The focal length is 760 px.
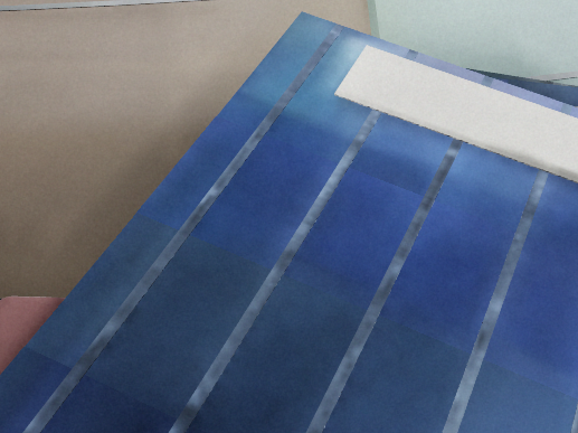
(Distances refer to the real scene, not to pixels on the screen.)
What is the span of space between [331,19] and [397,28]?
0.066ft

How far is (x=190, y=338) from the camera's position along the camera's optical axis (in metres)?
0.12

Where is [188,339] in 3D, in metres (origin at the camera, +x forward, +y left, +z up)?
(0.115, 0.015, -0.019)

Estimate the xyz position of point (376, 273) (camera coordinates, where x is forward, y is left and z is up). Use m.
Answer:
(0.125, -0.014, -0.009)

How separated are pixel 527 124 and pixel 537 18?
0.270ft

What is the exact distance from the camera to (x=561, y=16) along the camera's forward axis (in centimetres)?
21.6

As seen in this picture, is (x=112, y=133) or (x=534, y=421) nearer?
(x=534, y=421)

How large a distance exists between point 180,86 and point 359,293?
0.341 ft

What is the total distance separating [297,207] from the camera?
133mm

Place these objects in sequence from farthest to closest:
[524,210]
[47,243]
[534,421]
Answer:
[47,243] > [524,210] > [534,421]

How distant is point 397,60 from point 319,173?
0.04m

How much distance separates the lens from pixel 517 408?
0.361 feet

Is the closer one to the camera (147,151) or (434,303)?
(434,303)

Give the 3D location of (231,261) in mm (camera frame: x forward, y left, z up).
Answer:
(125, 9, -7)

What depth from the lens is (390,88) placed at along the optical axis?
15.3 cm

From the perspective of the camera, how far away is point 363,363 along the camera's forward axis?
11.4 centimetres

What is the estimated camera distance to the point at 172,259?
125mm

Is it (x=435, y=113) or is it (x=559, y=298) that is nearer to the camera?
(x=559, y=298)

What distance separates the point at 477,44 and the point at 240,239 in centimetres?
11.5

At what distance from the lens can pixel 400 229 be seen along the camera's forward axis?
0.13 meters

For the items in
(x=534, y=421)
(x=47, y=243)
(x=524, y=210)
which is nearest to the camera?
(x=534, y=421)

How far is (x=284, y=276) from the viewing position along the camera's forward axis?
4.85 inches
